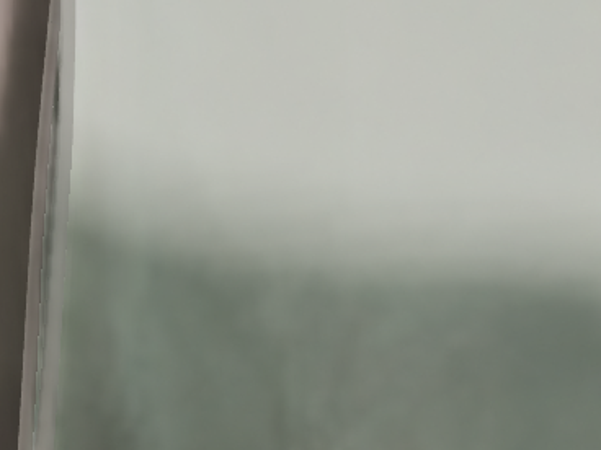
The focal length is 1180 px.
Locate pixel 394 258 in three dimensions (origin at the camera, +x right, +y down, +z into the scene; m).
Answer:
(0.008, 0.003, 0.101)

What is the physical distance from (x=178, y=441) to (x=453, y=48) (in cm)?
4.4

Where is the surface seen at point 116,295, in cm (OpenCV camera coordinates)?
(-1.4, 0.6, 9.2)

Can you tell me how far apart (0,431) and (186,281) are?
2.83 inches

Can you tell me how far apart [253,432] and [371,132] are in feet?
0.094

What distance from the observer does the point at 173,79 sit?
9.6 cm

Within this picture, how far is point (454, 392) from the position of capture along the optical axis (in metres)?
0.104

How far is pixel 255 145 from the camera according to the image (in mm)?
98

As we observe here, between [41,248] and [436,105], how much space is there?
0.037 metres

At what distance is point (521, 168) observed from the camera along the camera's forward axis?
0.110 metres

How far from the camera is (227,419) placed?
9.0 centimetres

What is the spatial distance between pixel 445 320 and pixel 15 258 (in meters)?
0.069

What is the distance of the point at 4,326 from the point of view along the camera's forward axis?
15.2 cm

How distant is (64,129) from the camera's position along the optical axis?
98 mm

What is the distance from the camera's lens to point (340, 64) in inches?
4.01

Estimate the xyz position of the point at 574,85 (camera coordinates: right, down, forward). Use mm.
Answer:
(26, -13, 113)

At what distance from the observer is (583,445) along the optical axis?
0.376ft

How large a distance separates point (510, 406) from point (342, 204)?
0.026 metres
